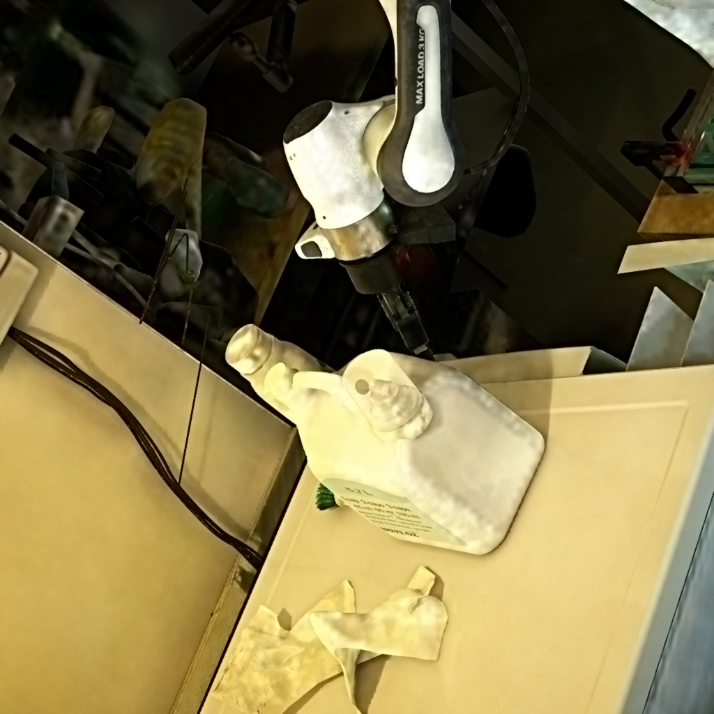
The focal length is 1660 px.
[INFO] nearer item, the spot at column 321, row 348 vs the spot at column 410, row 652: spot at column 410, row 652
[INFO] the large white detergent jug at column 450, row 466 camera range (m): 1.85
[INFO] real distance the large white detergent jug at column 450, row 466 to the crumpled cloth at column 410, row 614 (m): 0.18
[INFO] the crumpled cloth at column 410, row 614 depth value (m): 1.89
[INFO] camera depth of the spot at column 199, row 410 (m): 2.31
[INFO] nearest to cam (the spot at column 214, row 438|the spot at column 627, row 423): spot at column 627, row 423
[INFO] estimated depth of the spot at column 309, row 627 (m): 2.06
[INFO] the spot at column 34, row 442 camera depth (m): 2.15
